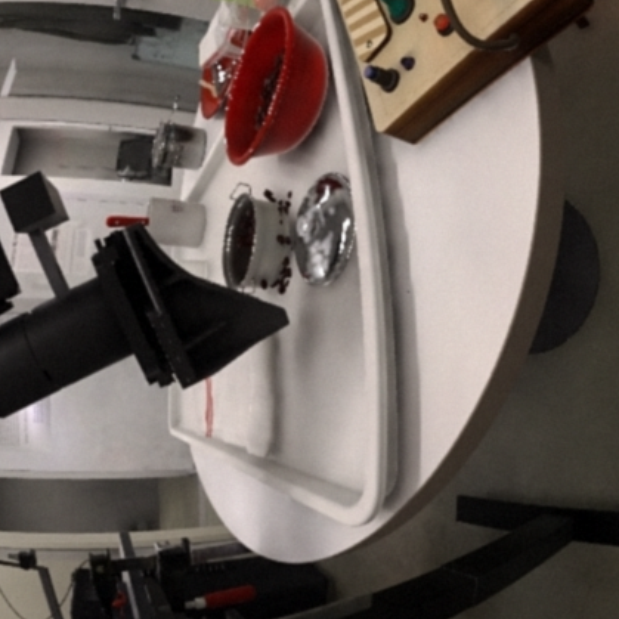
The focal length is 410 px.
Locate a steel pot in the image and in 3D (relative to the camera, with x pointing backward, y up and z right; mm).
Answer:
(266,234), at (-366, 68, -38)

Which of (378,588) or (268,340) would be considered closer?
(268,340)

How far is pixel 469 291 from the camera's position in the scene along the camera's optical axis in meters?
0.206

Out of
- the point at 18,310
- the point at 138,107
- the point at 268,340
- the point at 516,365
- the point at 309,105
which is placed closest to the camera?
the point at 516,365

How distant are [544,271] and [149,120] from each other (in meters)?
1.965

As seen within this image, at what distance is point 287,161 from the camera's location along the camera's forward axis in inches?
15.82

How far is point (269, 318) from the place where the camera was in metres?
0.269

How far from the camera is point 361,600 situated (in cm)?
31.8

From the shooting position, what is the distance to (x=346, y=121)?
0.257 metres

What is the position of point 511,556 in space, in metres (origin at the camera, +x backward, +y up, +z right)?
(-0.538, -0.390, 0.350)

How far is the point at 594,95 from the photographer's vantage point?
71.4 cm

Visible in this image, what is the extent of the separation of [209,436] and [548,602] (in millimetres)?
903

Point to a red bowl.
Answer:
(290, 93)

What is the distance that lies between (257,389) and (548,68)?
343 mm

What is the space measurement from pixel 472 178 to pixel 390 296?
9.0 centimetres

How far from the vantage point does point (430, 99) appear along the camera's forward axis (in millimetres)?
200

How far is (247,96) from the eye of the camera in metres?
0.409

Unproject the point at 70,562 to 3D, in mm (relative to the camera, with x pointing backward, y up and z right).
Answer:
(-1280, -1065, -975)

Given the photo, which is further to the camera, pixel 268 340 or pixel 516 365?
pixel 268 340
